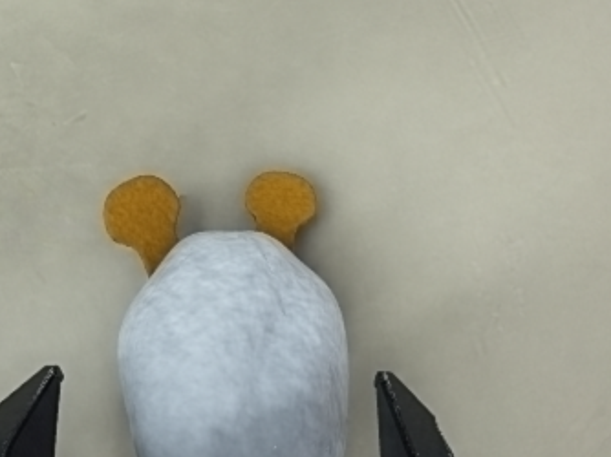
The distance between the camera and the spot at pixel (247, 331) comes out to 11.4 cm.
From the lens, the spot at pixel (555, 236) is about 18.2 cm away.
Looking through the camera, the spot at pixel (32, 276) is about 16.4 cm away.
